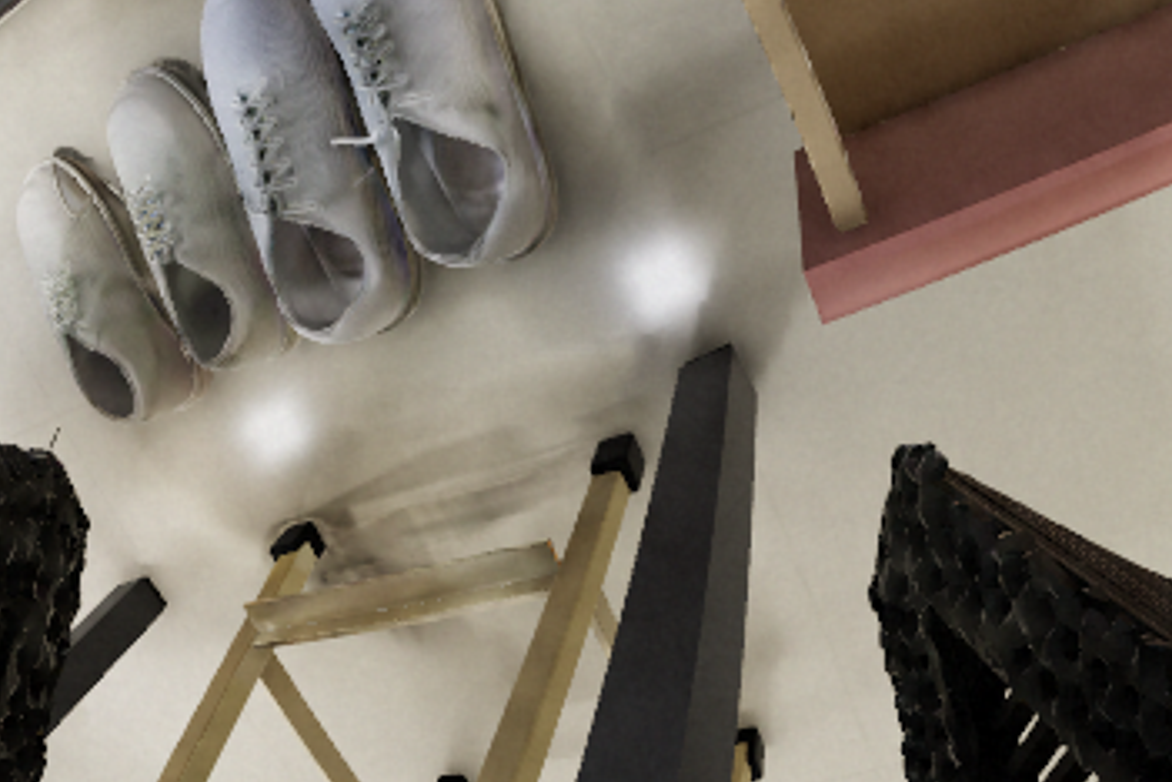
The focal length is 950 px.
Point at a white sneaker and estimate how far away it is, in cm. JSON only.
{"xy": [445, 68], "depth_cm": 58.2}
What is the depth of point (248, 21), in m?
0.625
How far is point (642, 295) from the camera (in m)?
0.668
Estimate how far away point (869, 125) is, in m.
0.374
